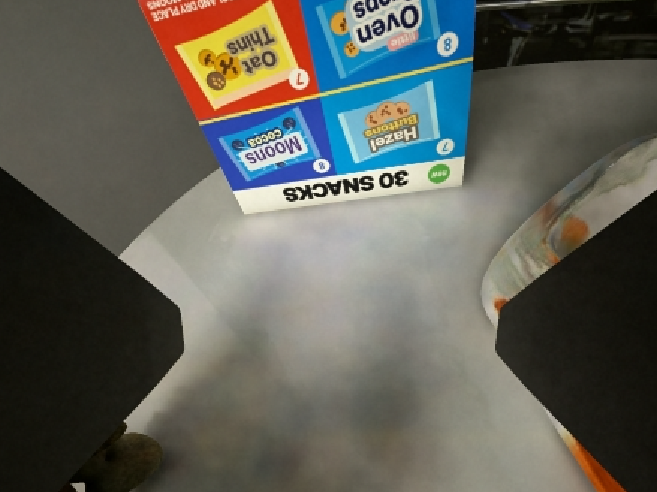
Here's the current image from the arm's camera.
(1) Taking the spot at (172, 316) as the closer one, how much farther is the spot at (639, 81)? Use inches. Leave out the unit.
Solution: 14.2
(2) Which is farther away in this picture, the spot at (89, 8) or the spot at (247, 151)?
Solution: spot at (89, 8)
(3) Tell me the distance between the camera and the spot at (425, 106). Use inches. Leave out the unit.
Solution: 11.7
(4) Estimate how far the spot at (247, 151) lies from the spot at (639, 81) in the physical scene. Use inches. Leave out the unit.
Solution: 20.1
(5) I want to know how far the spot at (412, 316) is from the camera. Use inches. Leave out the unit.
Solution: 10.0
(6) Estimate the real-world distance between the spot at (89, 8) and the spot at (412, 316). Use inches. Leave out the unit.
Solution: 24.1
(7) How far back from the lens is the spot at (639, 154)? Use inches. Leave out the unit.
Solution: 8.6
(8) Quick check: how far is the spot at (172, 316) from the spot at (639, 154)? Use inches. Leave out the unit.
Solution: 11.3
